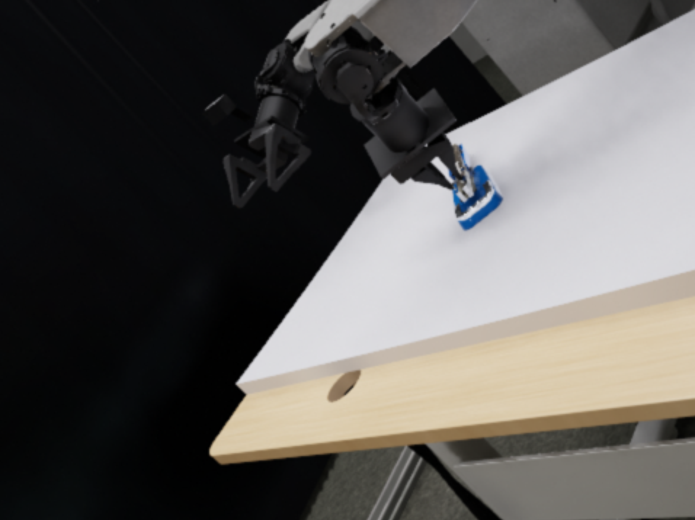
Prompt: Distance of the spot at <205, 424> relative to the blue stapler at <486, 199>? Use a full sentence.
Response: Measured point to point, the blue stapler at <486, 199> and the spot at <205, 424> are 1.30 m apart.

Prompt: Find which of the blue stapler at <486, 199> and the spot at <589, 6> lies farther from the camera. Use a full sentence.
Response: Between the blue stapler at <486, 199> and the spot at <589, 6>, the object deeper in the scene is the spot at <589, 6>.

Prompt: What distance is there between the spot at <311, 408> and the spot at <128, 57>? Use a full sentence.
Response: The spot at <311, 408> and the spot at <128, 57> are 1.55 m apart.

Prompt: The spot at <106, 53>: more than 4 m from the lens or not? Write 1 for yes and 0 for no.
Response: 0

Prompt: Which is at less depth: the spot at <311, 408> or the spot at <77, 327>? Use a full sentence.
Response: Checking the spot at <311, 408> against the spot at <77, 327>, the one with less depth is the spot at <311, 408>.

